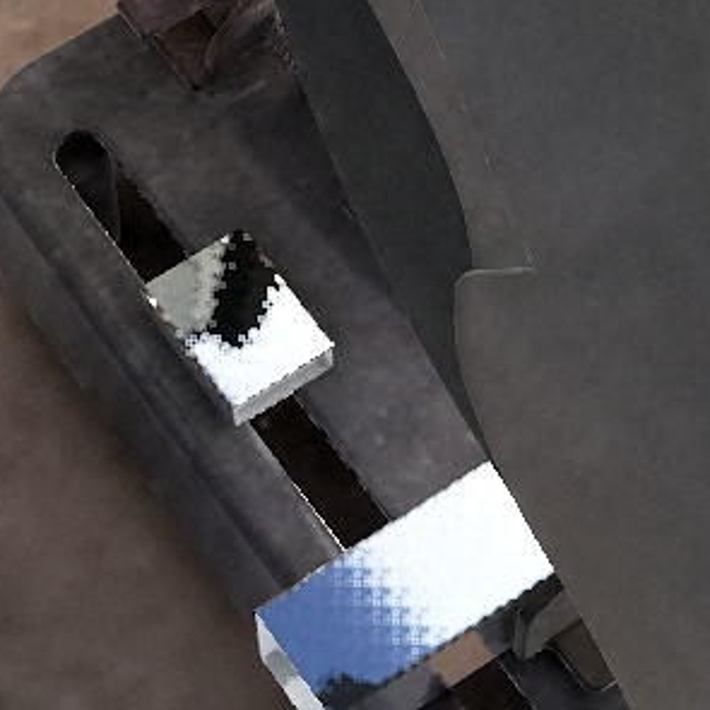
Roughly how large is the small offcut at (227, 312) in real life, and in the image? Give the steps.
Real size ~ 5.2 cm
Edges: (188, 258), (288, 394)
Apparent size = sqrt((288 - 188)**2 + (394 - 258)**2) = 169 px
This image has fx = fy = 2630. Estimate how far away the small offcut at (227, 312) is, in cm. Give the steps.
Depth = focal length * real size / apparent size = 2630 * 5.2 / 169 = 80.9 cm
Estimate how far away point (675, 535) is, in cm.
41.9
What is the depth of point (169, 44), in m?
0.85
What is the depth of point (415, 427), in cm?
78.9
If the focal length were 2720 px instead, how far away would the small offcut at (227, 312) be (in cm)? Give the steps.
Depth = focal length * real size / apparent size = 2720 * 5.2 / 169 = 83.7 cm
